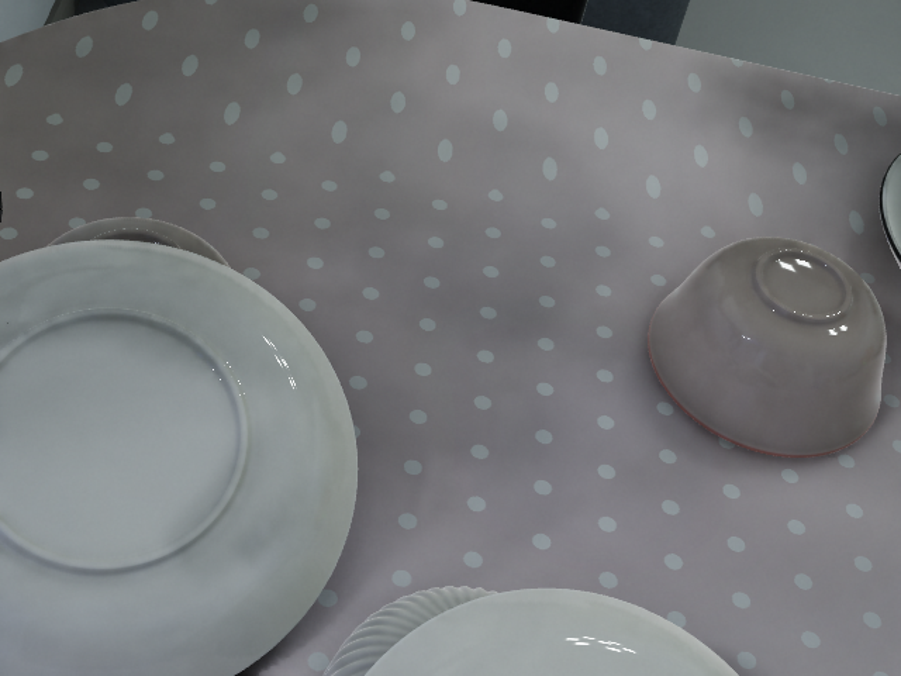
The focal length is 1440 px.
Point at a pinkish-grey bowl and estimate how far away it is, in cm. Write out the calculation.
Pixel: (742, 313)
Opposite edges: (696, 269), (862, 435)
Apparent span = √((862 - 696)² + (435 - 269)²) = 235 px
Physical span ≈ 11.8 cm
Depth = focal length · physical span / apparent span = 1440 · 11.8 / 235 = 72.3 cm
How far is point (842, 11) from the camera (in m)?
2.512
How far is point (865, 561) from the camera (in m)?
0.680
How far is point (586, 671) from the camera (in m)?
0.521
